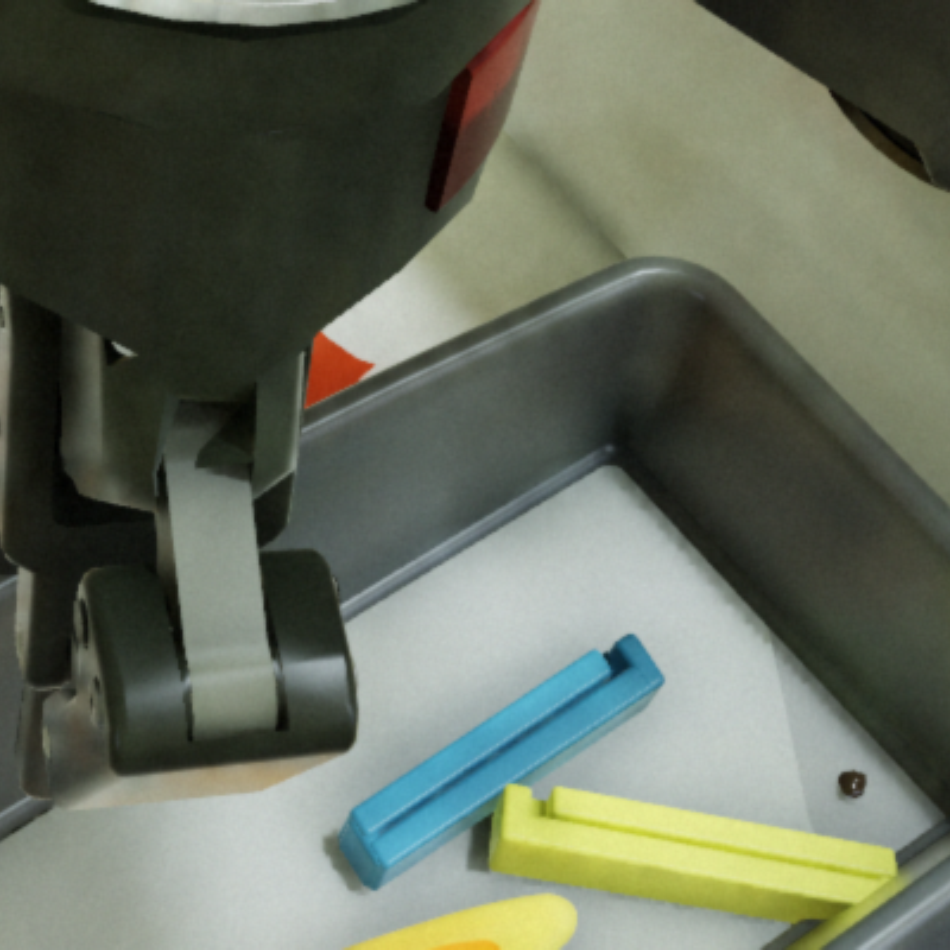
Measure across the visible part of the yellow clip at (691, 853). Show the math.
Physical size ~ 1.5 cm
Edge pixels: (683, 904), (699, 812)
Size in the image = sqrt((699 - 683)**2 + (904 - 812)**2) = 93 px
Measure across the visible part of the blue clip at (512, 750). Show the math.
Physical size ~ 6.0 cm
Edge pixels: (349, 859), (651, 658)
Size in the image = sqrt((651 - 349)**2 + (859 - 658)**2) = 363 px
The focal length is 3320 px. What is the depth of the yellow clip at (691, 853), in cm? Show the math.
Distance = focal length * physical size / size in the image = 3320 * 1.5 / 93 = 53.5 cm
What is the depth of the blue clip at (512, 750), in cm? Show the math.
Distance = focal length * physical size / size in the image = 3320 * 6.0 / 363 = 54.9 cm
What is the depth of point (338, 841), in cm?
52.0
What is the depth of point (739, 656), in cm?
54.7
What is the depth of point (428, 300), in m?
0.591
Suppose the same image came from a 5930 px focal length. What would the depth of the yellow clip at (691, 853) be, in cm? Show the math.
Distance = focal length * physical size / size in the image = 5930 * 1.5 / 93 = 95.6 cm
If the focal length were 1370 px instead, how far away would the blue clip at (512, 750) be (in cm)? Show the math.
Distance = focal length * physical size / size in the image = 1370 * 6.0 / 363 = 22.6 cm
